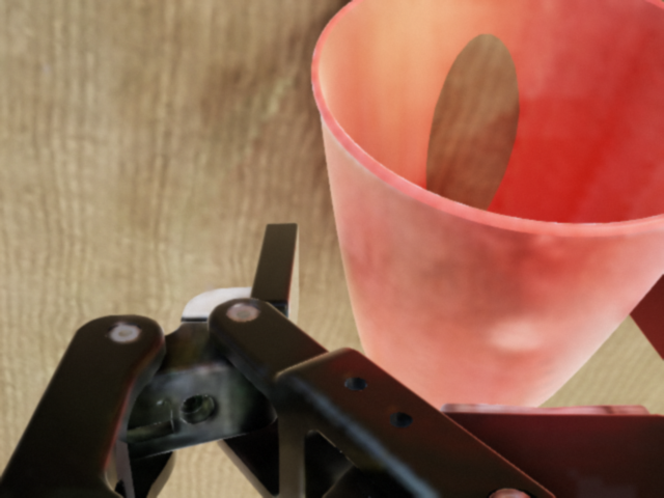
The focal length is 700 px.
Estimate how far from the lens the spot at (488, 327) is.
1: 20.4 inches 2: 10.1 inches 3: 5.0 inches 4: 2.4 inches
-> 3
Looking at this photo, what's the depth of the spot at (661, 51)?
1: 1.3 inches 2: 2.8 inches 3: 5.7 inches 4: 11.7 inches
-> 3
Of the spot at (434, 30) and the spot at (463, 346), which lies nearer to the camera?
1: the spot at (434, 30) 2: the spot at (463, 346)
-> 2
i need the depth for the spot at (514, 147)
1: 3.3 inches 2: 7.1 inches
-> 2
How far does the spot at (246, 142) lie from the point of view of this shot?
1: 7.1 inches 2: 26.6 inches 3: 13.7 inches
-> 1
